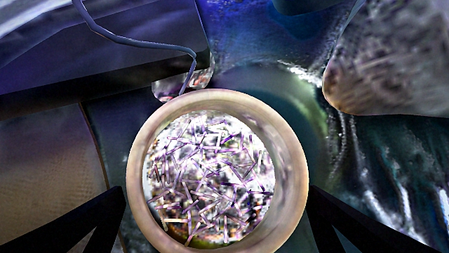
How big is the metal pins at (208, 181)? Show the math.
Real size ~ 7.3 cm
Endpoints: (159, 132), (254, 227)
Size in the image = sqrt((254 - 159)**2 + (227 - 132)**2) = 134 px
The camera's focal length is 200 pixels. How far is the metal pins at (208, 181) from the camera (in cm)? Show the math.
Distance = focal length * real size / size in the image = 200 * 7.3 / 134 = 10.9 cm
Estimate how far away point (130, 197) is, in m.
0.099
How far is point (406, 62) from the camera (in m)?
0.104
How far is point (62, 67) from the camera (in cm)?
10.8
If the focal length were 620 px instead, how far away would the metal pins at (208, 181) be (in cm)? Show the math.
Distance = focal length * real size / size in the image = 620 * 7.3 / 134 = 33.8 cm
